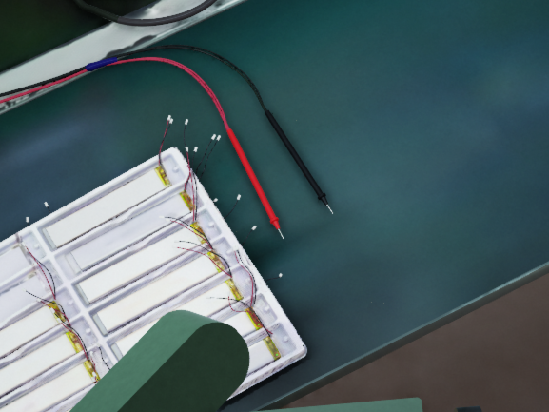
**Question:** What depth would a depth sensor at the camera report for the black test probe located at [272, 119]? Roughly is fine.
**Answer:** 208cm

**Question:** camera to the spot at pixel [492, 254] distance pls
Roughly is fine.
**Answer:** 203cm

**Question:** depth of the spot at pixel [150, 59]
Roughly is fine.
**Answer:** 211cm

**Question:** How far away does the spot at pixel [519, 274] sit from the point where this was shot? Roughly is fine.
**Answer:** 202cm

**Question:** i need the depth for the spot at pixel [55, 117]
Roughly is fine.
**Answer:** 209cm

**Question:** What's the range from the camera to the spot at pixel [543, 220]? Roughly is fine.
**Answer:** 205cm

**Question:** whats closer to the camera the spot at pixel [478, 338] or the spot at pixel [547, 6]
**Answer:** the spot at pixel [547, 6]

